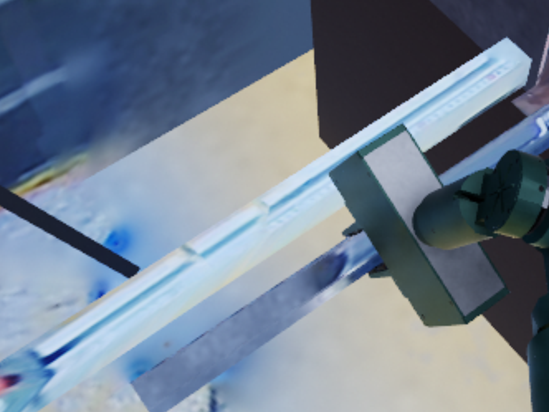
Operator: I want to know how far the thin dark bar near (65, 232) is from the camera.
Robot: I'd estimate 161.0 cm.
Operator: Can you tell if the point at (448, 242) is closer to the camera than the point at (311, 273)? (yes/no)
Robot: Yes
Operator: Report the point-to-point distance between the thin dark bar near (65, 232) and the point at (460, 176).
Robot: 92.8 cm
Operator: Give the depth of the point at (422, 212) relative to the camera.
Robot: Close to 63.1 cm.
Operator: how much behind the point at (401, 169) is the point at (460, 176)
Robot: 18.0 cm more distance.
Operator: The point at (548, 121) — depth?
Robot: Looks like 87.3 cm.
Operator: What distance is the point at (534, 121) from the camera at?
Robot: Roughly 87.1 cm from the viewpoint.
